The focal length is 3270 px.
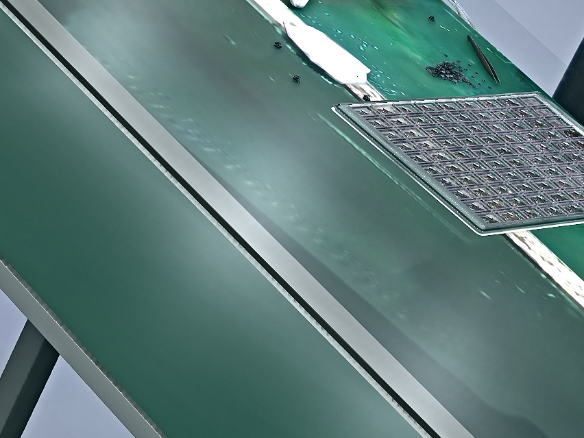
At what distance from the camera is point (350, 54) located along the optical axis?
4457mm

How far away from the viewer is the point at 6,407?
13.074 feet

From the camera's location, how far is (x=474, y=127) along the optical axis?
4412 millimetres

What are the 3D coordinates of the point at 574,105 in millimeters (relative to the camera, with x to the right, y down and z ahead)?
(410, -164, 4758)

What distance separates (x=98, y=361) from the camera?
3.477m

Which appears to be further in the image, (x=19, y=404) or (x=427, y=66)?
(x=427, y=66)

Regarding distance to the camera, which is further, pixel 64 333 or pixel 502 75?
pixel 502 75

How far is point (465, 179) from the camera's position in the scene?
4252 mm

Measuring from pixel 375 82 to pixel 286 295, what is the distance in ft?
2.292

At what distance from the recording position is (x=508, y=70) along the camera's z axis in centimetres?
466.8

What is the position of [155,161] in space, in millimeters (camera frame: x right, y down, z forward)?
(-165, -70, 3946)

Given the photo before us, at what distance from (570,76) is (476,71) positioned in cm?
21.1

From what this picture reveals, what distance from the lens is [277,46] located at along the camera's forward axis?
438.6 cm

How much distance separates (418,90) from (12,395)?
810 millimetres

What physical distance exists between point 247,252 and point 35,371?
320mm

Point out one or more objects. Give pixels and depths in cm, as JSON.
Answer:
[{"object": "compartment tray", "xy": [454, 158], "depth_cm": 428.7}, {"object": "white folded cloth", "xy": [356, 72], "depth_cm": 440.7}]

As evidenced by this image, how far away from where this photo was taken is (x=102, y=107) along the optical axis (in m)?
4.012

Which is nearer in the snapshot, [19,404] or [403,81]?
[19,404]
